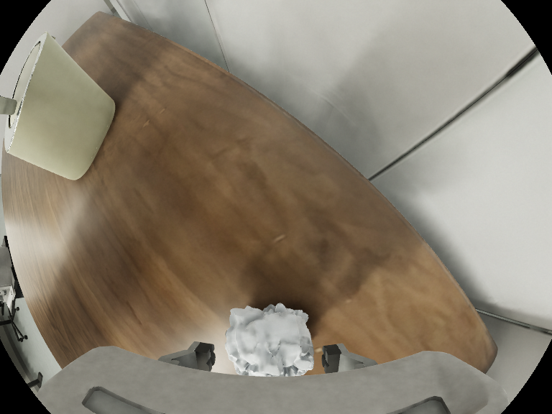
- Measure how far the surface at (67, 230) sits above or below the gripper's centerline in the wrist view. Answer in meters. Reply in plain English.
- Measured in the wrist cam image, the surface at (67, 230)'s vertical distance from the end effector's aim line is 0.08 m up.
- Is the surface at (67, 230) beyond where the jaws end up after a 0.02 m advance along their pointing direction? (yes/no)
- Yes
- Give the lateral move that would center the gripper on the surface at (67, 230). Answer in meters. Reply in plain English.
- Laterally, the surface at (67, 230) lies away from the gripper tips by 0.29 m to the left.
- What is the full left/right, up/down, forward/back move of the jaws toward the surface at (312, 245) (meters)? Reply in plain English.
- To land the fingertips on the surface at (312, 245), translate the gripper 0.04 m to the right, 0.08 m up and 0.04 m forward.
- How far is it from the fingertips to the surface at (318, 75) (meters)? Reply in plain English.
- Straight-line range from the fingertips to the surface at (318, 75): 0.30 m.
